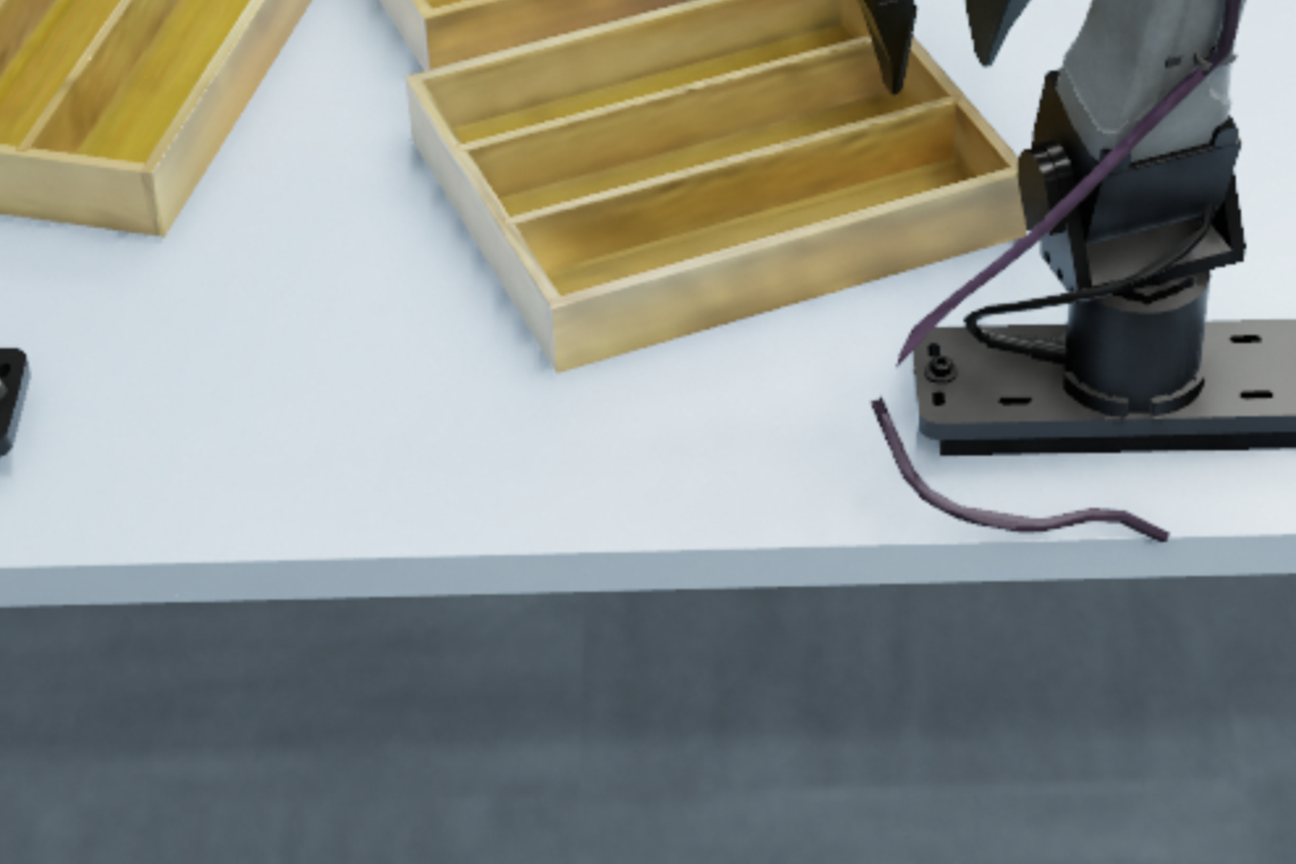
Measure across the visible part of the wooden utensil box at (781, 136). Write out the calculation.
Real span ≈ 26.0 cm
Opposite edges: (468, 228), (955, 86)
Apparent span = √((955 − 468)² + (228 − 86)²) = 507 px
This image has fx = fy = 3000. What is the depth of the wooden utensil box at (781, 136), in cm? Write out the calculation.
Distance from the camera = focal length × real span ÷ apparent span = 3000 × 26.0 ÷ 507 = 153.8 cm
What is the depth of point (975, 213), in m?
1.474
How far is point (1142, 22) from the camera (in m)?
1.216
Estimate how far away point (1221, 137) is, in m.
1.283
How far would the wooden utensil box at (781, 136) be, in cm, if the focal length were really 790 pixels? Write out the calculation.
Distance from the camera = focal length × real span ÷ apparent span = 790 × 26.0 ÷ 507 = 40.5 cm
